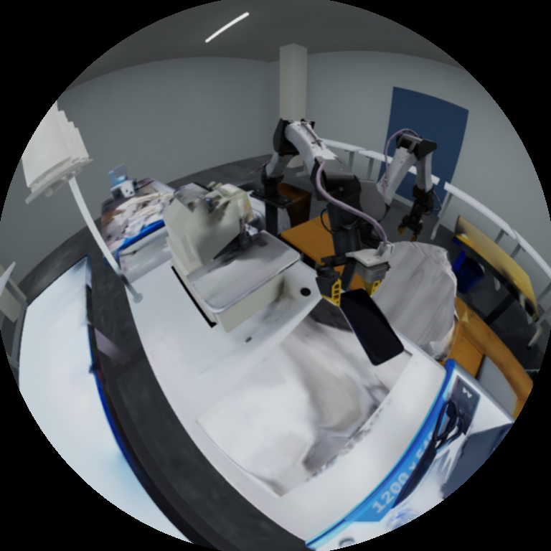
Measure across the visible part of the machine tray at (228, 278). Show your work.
True size ≈ 14.9 cm
Opposite edges: (230, 251), (268, 304)
Size in the image = sqrt((268 - 230)^2 + (304 - 251)^2) = 65 px
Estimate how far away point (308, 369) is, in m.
0.345
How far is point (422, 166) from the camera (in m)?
0.461
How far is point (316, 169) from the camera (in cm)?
33.8
